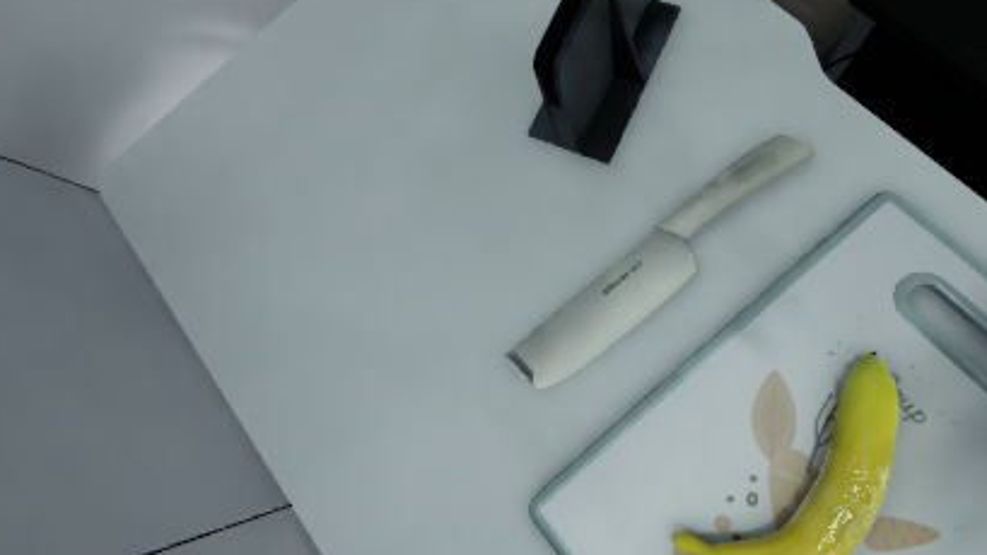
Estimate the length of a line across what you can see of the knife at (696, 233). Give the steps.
Real size ≈ 28.4 cm
Edges: (526, 378), (803, 143)
Apparent size = √((803 − 526)² + (378 − 143)²) = 363 px
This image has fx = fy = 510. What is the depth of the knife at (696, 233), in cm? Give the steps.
Distance from the camera = focal length × real size / apparent size = 510 × 28.4 / 363 = 39.9 cm
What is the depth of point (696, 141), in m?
0.426
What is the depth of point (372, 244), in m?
0.456
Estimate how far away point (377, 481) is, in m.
0.411
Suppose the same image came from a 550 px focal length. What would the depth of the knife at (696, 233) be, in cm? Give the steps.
Distance from the camera = focal length × real size / apparent size = 550 × 28.4 / 363 = 43.0 cm
